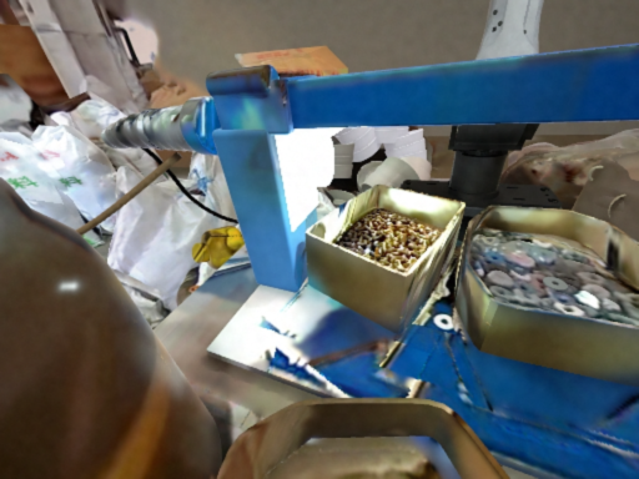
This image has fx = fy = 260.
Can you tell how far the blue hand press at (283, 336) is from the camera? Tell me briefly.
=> The depth is 20.2 cm.
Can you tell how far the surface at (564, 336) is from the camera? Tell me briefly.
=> The depth is 14.8 cm.
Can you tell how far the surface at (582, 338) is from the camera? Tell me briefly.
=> The depth is 14.5 cm.
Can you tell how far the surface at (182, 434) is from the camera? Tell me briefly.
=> The depth is 10.6 cm.
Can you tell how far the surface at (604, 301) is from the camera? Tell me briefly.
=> The depth is 17.6 cm.
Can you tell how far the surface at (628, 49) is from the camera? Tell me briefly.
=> The depth is 9.5 cm.
